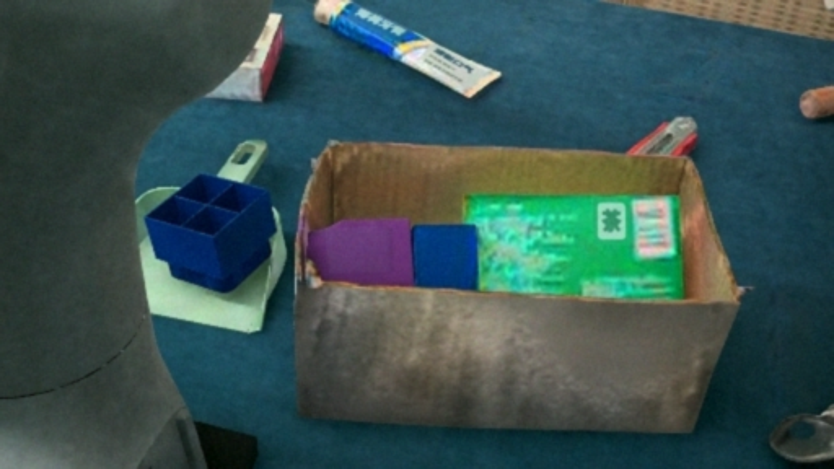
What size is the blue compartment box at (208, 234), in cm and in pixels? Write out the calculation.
Actual size ≈ 9.0 cm
Endpoints: (169, 269), (263, 188)
Size in pixels = sqrt((263 - 169)^2 + (269 - 188)^2) = 124 px
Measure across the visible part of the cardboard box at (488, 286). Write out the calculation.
Actual size ≈ 26.2 cm
Endpoints: (295, 280), (739, 296)
Size in pixels = sqrt((739 - 295)^2 + (296 - 280)^2) = 444 px
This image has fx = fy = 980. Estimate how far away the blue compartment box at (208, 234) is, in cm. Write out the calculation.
Distance = focal length * actual size / size in pixels = 980 * 9.0 / 124 = 71.1 cm
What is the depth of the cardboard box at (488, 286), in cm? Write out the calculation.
Distance = focal length * actual size / size in pixels = 980 * 26.2 / 444 = 57.8 cm
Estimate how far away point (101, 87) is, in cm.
32.6
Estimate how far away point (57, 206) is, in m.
0.374
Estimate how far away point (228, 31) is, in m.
0.327
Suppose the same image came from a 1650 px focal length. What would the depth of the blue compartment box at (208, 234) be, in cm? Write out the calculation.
Distance = focal length * actual size / size in pixels = 1650 * 9.0 / 124 = 119.8 cm
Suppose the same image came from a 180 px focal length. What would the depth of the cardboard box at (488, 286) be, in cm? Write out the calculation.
Distance = focal length * actual size / size in pixels = 180 * 26.2 / 444 = 10.6 cm
